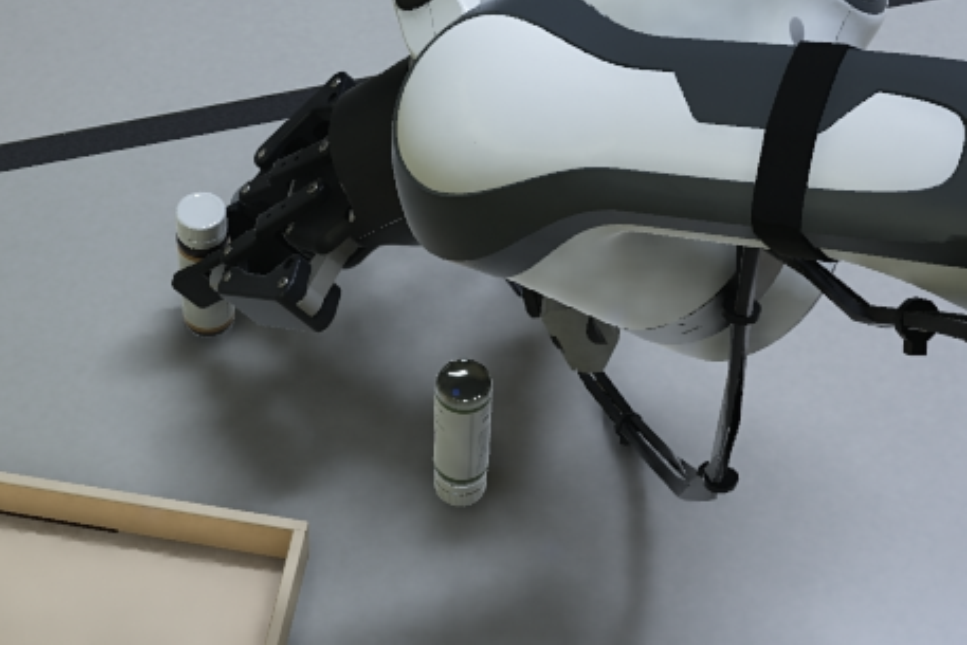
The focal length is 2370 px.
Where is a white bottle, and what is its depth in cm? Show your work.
Pixel: (453, 438)
Edges: (433, 422), (490, 422)
Apparent span = 490 - 433 = 57 px
Actual span: about 2.4 cm
Distance = focal length * actual span / apparent span = 2370 * 2.4 / 57 = 99.8 cm
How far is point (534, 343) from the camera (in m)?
1.103
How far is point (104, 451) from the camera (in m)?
1.071
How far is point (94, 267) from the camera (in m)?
1.142
